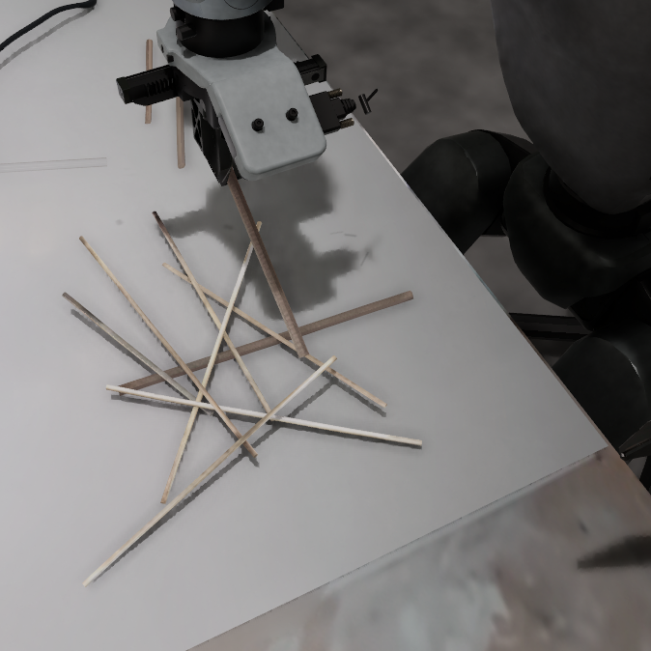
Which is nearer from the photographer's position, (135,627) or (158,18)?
(135,627)

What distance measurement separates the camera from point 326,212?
66.6cm

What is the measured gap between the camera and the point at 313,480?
0.543 m

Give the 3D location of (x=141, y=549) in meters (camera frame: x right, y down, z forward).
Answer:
(-0.106, 0.129, 0.516)

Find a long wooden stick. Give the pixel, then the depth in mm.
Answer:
(190, 374), 568 mm

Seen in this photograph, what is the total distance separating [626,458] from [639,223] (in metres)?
0.337

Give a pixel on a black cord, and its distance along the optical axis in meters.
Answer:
[66, 7], 0.769 meters

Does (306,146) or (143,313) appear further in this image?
(143,313)

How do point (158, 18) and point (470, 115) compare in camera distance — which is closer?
point (158, 18)

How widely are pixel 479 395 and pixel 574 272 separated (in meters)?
0.177

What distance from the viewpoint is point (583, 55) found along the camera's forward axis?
18.74 inches

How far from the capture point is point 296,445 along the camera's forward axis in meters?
0.556

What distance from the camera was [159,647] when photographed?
0.485 meters

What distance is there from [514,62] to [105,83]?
0.345 meters

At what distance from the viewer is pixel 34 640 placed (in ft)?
1.590

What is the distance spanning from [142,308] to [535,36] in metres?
0.309

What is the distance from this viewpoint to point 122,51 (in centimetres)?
76.4

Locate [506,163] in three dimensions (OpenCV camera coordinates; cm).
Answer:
(16.2, -14.5, 79.4)

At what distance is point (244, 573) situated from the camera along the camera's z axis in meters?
0.509

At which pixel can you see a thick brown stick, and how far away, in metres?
(240,200), 0.584 metres
